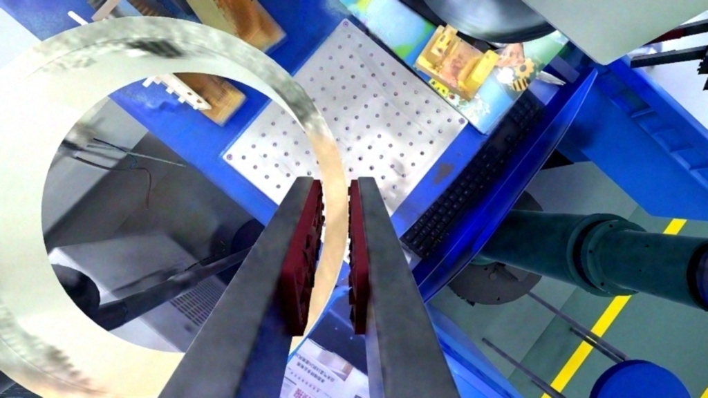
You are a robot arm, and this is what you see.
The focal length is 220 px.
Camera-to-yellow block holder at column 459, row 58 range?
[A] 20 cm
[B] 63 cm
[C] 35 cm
C
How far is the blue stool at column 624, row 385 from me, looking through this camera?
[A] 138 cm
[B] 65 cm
B
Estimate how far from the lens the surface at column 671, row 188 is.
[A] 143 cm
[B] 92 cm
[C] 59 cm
C
